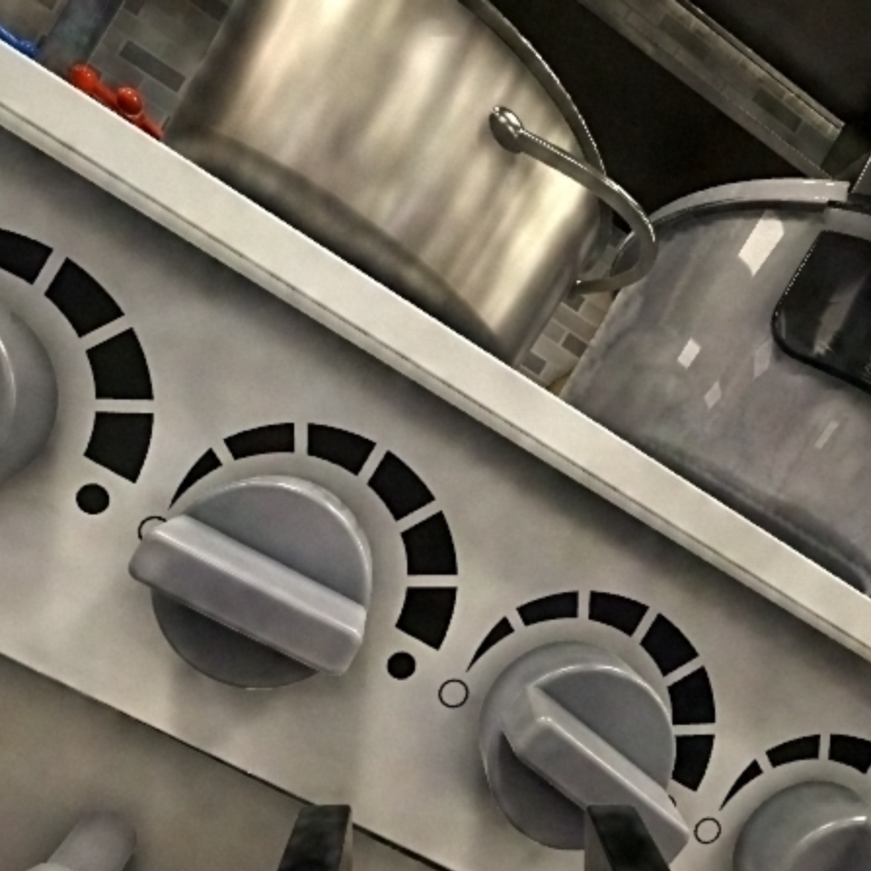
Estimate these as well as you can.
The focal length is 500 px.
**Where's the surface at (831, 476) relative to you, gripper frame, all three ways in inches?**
right by 3.6 inches, then up by 2.2 inches, then forward by 1.9 inches

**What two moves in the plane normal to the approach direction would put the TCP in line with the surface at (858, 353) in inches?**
right by 3.7 inches, then up by 3.4 inches

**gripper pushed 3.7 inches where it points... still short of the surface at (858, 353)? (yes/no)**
no

